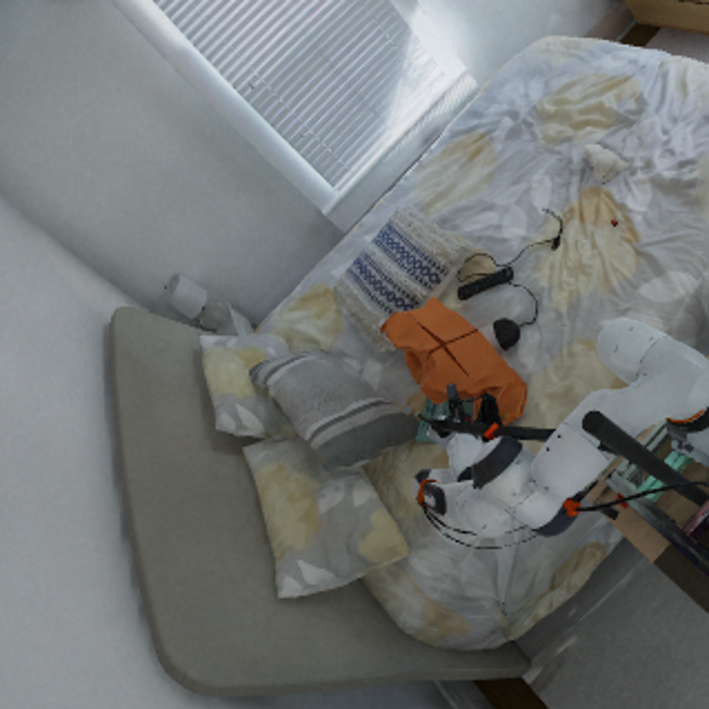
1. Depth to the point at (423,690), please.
Close to 1.92 metres.
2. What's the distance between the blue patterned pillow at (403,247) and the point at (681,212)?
Estimated: 0.99 metres.
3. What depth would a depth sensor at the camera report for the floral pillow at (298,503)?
The depth is 1.80 metres.
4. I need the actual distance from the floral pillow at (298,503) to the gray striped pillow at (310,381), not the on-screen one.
Best guess: 0.43 metres.
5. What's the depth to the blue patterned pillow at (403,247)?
The camera is 2.17 metres from the blue patterned pillow at (403,247).
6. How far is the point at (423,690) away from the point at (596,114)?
Looks like 2.15 metres.
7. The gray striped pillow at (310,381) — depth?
I'd say 2.04 metres.
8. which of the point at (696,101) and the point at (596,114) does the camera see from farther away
It's the point at (596,114).
